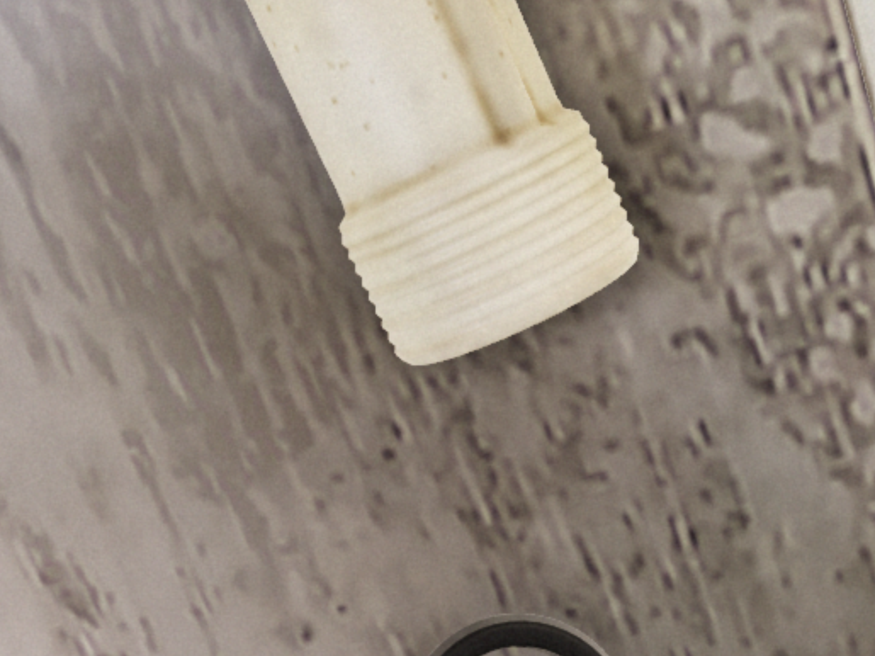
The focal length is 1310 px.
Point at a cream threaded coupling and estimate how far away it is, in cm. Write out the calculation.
Pixel: (524, 209)
Opposite edges: (331, 179), (550, 85)
Size in the image = sqrt((550 - 331)^2 + (179 - 85)^2) = 238 px
Actual size ≈ 2.6 cm
Distance from the camera = focal length * actual size / size in the image = 1310 * 2.6 / 238 = 14.3 cm
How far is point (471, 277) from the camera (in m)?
0.137
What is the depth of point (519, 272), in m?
0.137
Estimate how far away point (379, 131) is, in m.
0.136
